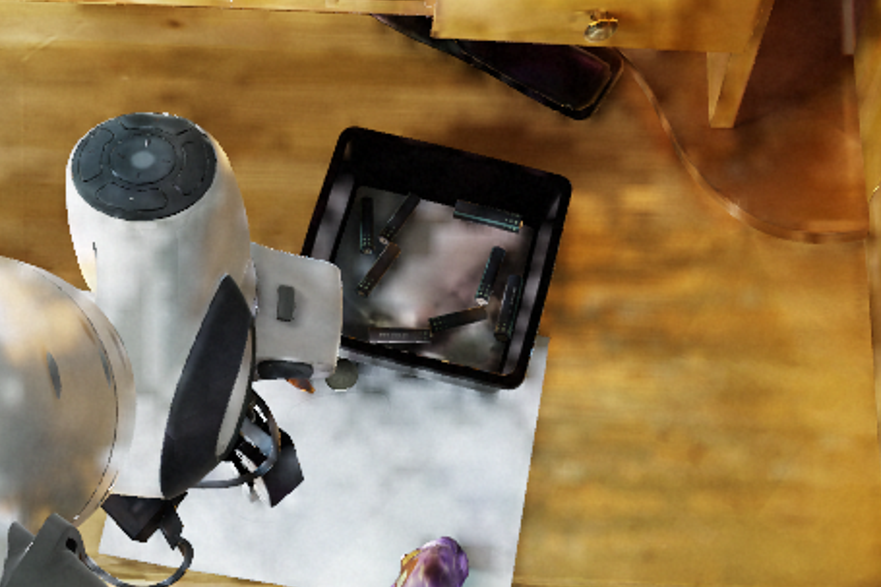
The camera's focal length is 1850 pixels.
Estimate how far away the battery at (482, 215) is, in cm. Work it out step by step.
True size ~ 5.0 cm
Endpoints: (455, 208), (522, 225)
Size in pixels = sqrt((522 - 455)**2 + (225 - 208)**2) = 69 px
Depth = focal length * true size / size in pixels = 1850 * 5.0 / 69 = 134.1 cm
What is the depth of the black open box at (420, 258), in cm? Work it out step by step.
True size ~ 17.3 cm
Endpoints: (308, 230), (547, 290)
Size in pixels = sqrt((547 - 308)**2 + (290 - 230)**2) = 246 px
Depth = focal length * true size / size in pixels = 1850 * 17.3 / 246 = 130.1 cm
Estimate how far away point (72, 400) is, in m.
0.59
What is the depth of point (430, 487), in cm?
127.5
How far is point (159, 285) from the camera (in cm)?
85.8
